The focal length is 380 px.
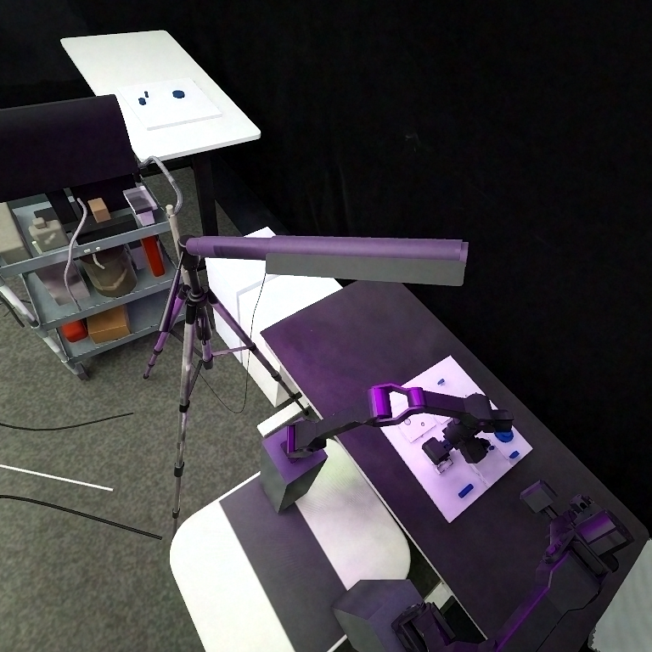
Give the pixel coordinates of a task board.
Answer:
[198, 108]

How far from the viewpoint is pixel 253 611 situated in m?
1.320

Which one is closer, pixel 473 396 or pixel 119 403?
pixel 473 396

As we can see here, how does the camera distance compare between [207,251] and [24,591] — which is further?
[24,591]

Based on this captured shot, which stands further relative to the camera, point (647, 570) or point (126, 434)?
point (126, 434)

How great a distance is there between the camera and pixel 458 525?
1.048 m

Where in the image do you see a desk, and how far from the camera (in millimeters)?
(229, 127), 1889 millimeters

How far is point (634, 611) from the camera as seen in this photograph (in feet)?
3.857

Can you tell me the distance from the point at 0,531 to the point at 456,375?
193.7cm

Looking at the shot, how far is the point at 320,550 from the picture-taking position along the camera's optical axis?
1.452m

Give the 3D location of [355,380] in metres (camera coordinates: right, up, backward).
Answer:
(0.096, -0.179, -1.245)

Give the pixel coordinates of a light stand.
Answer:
(324,261)

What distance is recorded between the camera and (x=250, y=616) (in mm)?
1312

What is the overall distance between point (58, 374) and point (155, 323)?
0.550 meters

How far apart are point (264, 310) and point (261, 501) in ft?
2.526

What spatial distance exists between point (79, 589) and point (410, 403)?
161.7cm

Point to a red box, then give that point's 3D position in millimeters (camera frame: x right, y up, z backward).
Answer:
[149, 247], at (-769, 343, -1661)

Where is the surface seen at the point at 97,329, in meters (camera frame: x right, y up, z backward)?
(-1.103, -0.018, -1.836)

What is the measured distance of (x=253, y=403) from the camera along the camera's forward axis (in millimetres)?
2040

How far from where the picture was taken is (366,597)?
3.639 ft

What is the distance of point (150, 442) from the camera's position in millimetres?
1853
